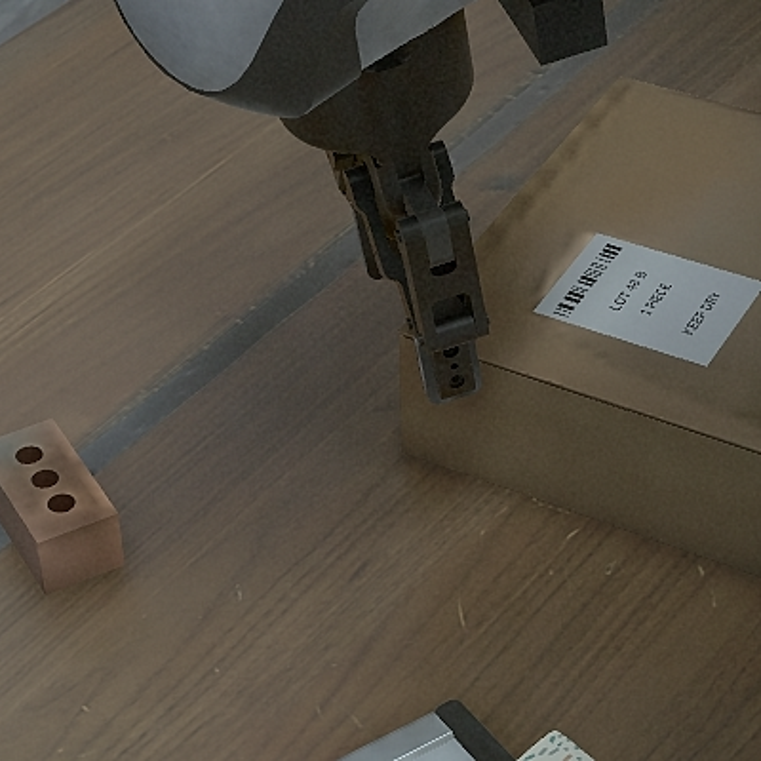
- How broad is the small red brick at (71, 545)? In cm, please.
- I'd put it at 4.4 cm.
